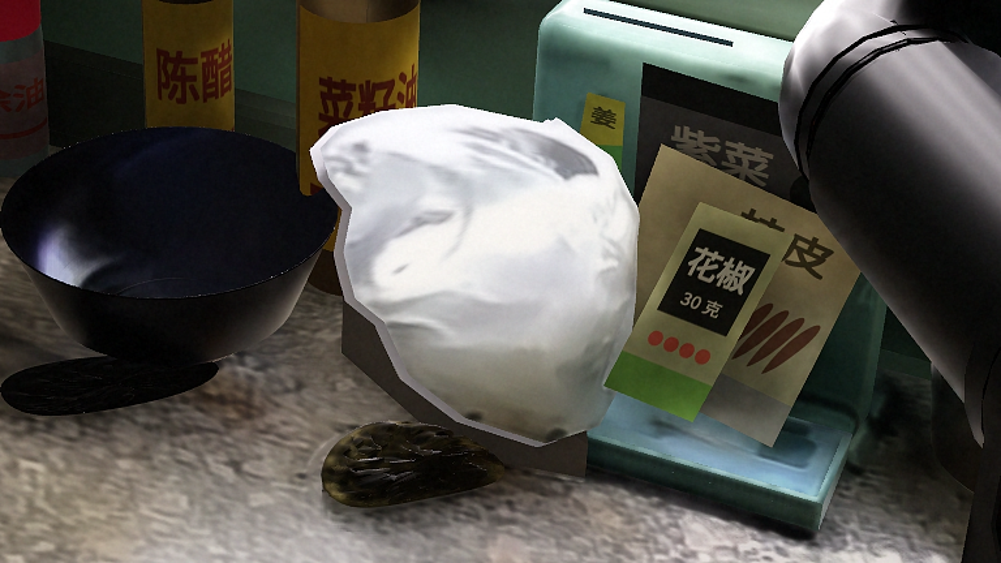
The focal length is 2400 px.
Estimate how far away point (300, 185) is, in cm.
158.1
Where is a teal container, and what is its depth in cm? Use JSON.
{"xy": [648, 357], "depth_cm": 141.8}
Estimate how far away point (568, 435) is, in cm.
143.0
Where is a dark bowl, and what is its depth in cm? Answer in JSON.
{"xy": [147, 261], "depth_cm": 161.2}
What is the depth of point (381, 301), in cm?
140.0
